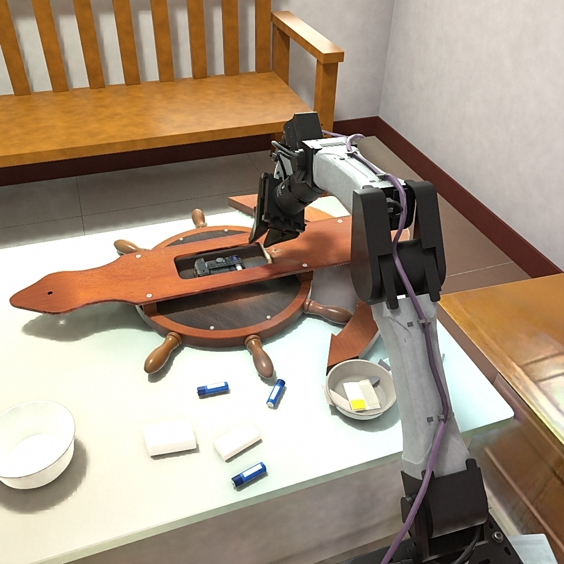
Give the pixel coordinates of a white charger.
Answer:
(177, 439)

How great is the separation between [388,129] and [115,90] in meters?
1.314

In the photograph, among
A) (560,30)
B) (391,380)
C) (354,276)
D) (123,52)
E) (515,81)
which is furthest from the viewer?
(123,52)

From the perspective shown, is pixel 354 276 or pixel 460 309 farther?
pixel 460 309

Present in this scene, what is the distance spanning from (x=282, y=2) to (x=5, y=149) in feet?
4.269

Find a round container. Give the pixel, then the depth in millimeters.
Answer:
(381,388), 888 millimeters

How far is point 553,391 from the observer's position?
1.151m

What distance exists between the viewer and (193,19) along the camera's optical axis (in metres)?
2.201

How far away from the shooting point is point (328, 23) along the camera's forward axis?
2490 millimetres

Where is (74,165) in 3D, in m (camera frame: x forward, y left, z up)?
(2.477, 0.922, 0.517)

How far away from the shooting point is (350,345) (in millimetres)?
933

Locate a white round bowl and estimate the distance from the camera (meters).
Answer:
(46, 427), 0.806 meters

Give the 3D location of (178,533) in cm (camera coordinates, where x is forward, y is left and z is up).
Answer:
(82.0, 15.2, -37.0)

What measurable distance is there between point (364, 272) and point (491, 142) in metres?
1.711

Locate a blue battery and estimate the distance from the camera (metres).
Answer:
(245, 477), 0.752 metres

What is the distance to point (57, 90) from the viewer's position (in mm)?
2192

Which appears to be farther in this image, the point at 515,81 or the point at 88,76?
the point at 88,76

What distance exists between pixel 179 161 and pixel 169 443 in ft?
6.717

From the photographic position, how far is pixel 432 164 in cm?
247.6

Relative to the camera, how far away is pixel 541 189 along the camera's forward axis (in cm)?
190.6

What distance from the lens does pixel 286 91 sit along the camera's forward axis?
227.0 centimetres

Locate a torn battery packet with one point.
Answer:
(365, 395)
